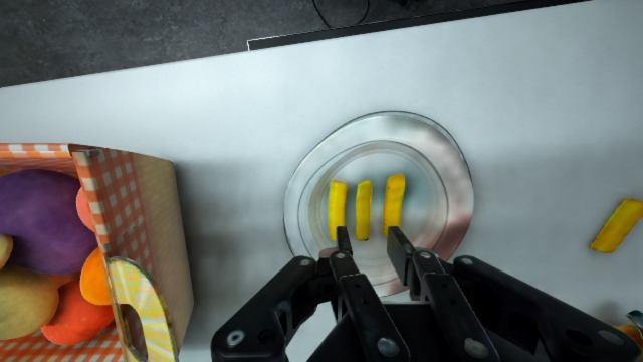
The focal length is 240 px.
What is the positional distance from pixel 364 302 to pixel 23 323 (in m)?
0.224

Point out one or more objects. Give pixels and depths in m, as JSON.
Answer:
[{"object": "yellow toy fry", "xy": [361, 223], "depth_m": 0.209}]

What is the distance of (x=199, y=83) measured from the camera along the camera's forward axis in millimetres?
190

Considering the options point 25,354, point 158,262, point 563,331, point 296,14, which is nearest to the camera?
point 563,331

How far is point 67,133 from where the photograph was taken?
0.647 feet

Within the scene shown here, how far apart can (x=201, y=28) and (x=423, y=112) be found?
1.090m

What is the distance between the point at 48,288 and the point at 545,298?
11.49 inches

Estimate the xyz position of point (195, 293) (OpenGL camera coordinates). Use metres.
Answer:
(-0.121, -0.108, -0.233)

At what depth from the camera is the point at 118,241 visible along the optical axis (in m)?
0.124

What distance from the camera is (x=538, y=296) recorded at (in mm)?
95

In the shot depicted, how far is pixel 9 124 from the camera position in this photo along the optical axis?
0.195 m

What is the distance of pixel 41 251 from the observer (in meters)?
0.161

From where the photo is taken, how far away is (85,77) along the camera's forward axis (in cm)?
18.8

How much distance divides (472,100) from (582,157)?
11.2 cm

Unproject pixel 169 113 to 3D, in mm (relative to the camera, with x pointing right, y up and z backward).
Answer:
(-122, 54, -195)

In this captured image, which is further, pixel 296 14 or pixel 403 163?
pixel 296 14

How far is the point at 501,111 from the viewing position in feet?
0.652
